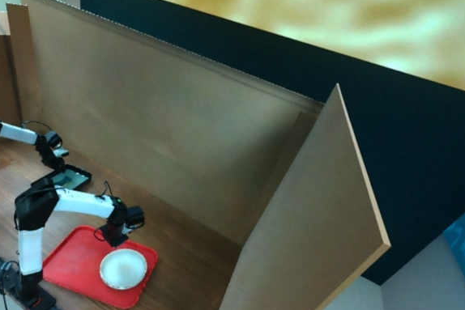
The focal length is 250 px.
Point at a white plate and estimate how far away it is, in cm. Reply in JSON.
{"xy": [130, 272], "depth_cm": 104.4}
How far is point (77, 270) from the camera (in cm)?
101.7
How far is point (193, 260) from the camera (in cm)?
119.3
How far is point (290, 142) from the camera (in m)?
0.981
